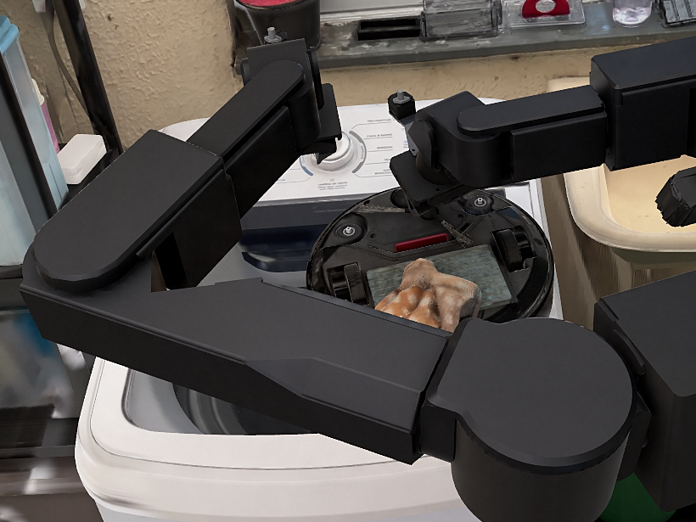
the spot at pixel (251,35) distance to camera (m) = 1.6
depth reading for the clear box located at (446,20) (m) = 1.5
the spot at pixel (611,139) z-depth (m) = 1.0
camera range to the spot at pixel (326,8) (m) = 1.6
